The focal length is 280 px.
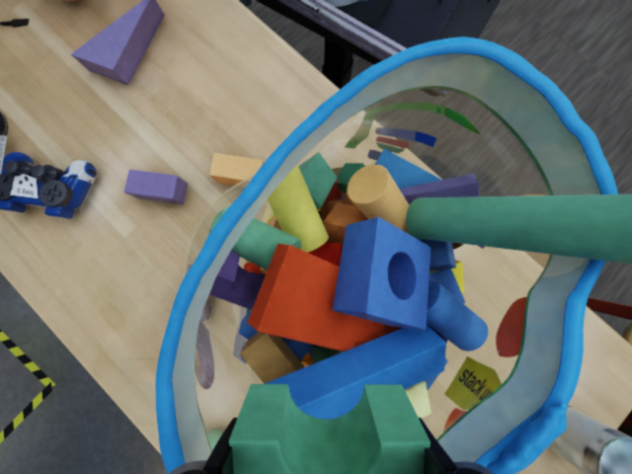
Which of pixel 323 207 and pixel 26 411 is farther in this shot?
pixel 26 411

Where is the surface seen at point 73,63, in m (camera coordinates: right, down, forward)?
(-0.420, -0.301, 0.494)

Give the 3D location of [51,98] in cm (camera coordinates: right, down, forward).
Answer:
(-45.0, -23.7, 48.6)

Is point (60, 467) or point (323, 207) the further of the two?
point (60, 467)

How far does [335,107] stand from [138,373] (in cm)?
47.0

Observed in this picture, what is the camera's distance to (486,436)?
6.67 inches

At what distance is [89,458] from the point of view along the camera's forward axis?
1.326 m

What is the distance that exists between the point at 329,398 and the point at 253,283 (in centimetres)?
11.5

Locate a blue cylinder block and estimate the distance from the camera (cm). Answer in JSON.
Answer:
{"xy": [473, 337], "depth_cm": 25.1}

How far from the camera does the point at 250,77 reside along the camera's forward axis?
489mm

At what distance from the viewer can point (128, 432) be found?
4.398 feet

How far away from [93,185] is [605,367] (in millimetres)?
844

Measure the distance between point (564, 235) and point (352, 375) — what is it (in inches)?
6.67

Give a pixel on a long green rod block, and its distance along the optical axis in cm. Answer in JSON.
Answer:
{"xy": [527, 220], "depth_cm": 18.5}

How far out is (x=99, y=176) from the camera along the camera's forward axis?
467 mm

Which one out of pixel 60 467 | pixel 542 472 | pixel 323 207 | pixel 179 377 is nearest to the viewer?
pixel 179 377

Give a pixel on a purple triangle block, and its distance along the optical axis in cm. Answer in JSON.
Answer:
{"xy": [128, 37], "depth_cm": 45.7}

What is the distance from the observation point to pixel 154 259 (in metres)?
0.448

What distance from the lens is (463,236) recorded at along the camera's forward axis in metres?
0.225

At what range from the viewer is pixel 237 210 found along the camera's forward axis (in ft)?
0.548
